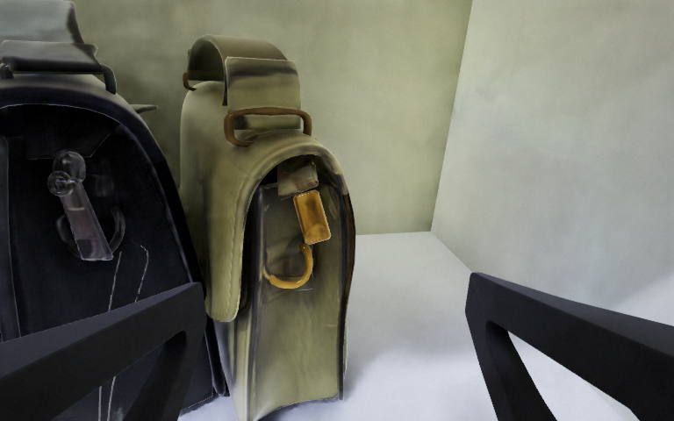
TCP vertical move in camera frame for point (223, 20):
Up
the olive green handbag located at (263, 265) depth along approach from the gripper tips:
3.6 cm
fingers-to-point (375, 71) vertical offset, gripper frame:
Up 5.4 cm
the olive green handbag located at (263, 265) side-to-side offset relative to the gripper:
Left 2.8 cm
fingers-to-point (260, 396) vertical offset, gripper frame:
Down 8.0 cm
forward distance from the fingertips along the gripper's axis to point (375, 71):
27.1 cm
left or right from the fingertips to point (260, 396):
Left
